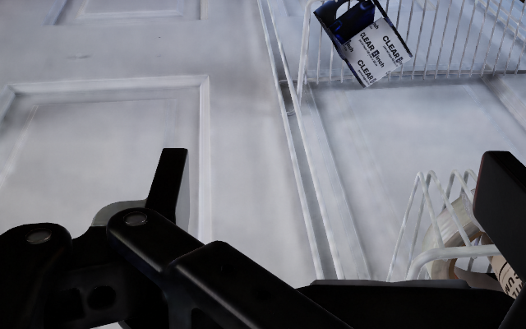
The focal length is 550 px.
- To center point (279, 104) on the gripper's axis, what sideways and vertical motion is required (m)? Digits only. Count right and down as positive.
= 0.013, 0.121
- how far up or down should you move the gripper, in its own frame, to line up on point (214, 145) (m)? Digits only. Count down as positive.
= 0.135
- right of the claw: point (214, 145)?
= nope
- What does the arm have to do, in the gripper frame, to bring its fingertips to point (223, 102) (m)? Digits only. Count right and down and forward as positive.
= -0.045, 0.121, 0.387
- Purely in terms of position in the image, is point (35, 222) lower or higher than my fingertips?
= lower
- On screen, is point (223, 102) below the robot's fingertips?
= nope
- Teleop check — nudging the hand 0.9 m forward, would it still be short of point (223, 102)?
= nope
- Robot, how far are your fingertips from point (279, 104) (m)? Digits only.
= 0.400
